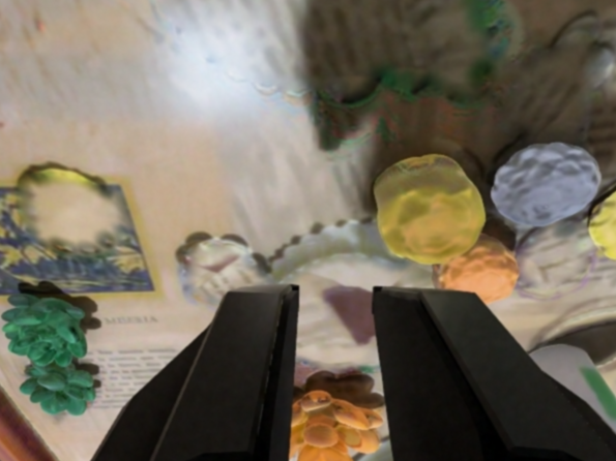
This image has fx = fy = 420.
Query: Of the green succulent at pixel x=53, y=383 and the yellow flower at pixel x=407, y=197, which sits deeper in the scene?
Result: green succulent
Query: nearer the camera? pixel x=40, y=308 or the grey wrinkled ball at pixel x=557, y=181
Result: grey wrinkled ball at pixel x=557, y=181
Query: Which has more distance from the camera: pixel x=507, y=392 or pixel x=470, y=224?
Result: pixel x=470, y=224
